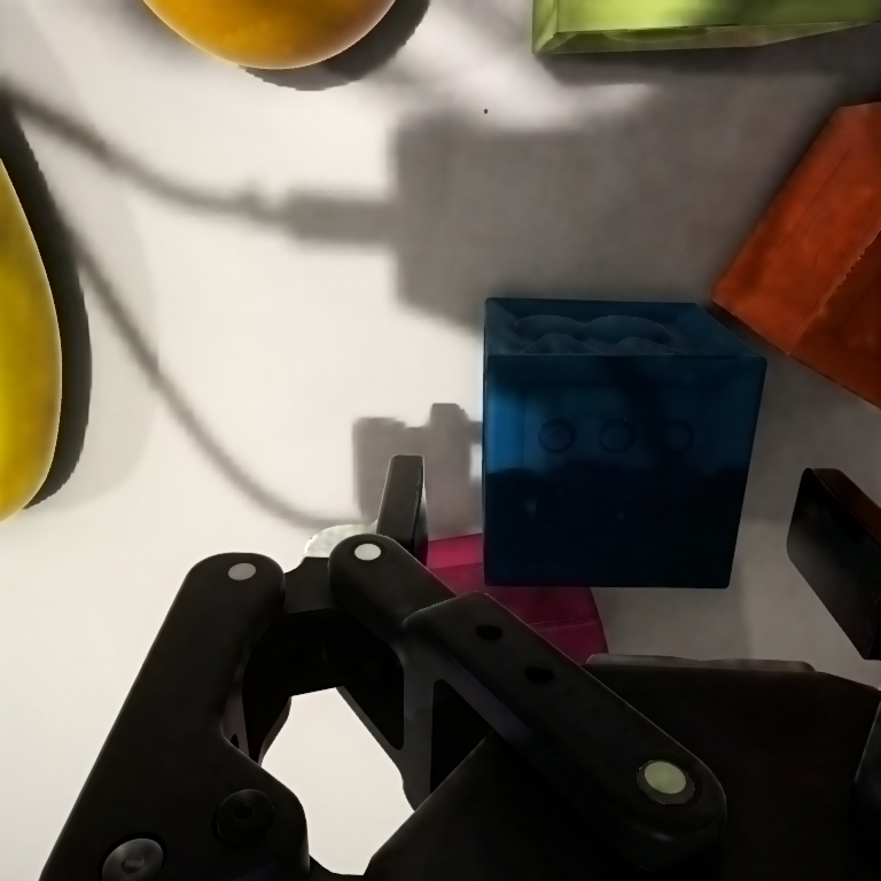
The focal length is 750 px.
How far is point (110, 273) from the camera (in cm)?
19.8
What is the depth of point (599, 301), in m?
0.194
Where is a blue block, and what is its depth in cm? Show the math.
Location: (608, 481)
Edge pixels: (482, 441), (752, 448)
Apparent span = sqrt((752 - 482)^2 + (448 - 441)^2) = 270 px
True span ≈ 5.5 cm
Depth = focal length * true span / apparent span = 750 * 5.5 / 270 = 15.3 cm
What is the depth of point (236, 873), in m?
0.068
